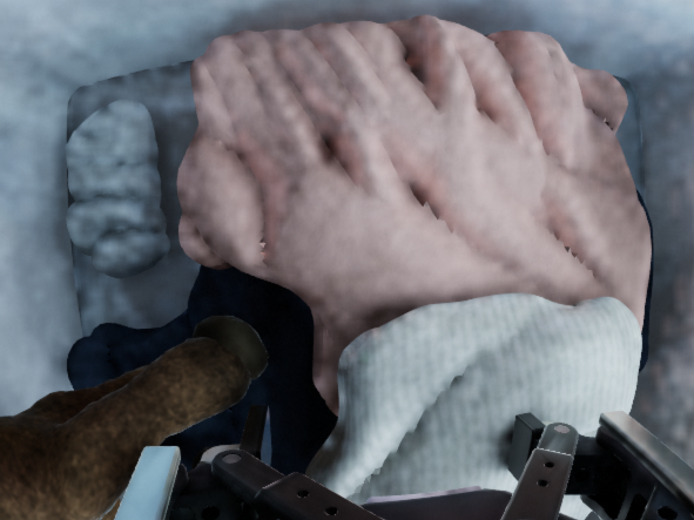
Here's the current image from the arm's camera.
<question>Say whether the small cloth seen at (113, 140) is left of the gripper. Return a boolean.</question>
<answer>true</answer>
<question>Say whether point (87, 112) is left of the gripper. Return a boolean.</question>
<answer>true</answer>
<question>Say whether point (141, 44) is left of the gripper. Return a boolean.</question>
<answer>true</answer>
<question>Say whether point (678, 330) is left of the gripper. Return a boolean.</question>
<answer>false</answer>
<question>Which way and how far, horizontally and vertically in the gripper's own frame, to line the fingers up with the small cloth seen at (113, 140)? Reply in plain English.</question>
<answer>To center the small cloth seen at (113, 140) on the tool axis, the gripper moves 12.7 cm left and 12.2 cm up.</answer>
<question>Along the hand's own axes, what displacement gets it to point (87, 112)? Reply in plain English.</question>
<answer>The hand-frame displacement from the fingertips to point (87, 112) is 16.2 cm left, 15.1 cm up and 7.4 cm forward.</answer>
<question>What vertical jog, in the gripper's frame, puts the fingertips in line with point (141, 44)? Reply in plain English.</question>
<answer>The gripper's vertical error to point (141, 44), expressed in its own frame, is 17.1 cm up.</answer>
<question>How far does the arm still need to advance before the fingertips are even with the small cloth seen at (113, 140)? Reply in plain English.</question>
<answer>The forward offset of the small cloth seen at (113, 140) from the gripper's fingertips along the tool axis is 4.3 cm.</answer>
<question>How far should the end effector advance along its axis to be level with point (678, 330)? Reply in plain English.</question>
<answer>Looking down the gripper's axis, the fingertips are behind point (678, 330) by 0.7 cm.</answer>
